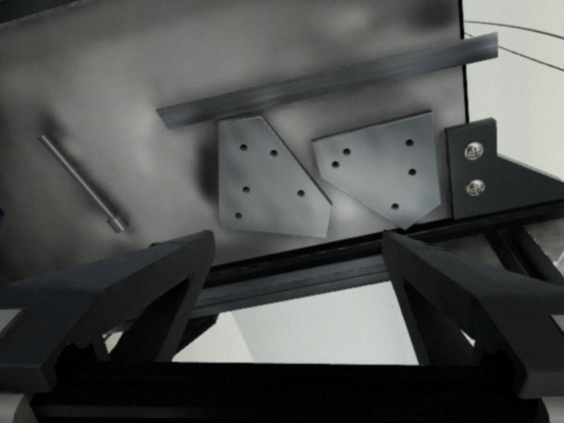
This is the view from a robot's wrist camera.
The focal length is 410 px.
breadth of the plate at (260, 165) = 4.7 centimeters.
depth reading for the thin metal rod = 22.2 centimeters.
the plate at (260, 165) depth (from camera) = 20.8 centimeters.
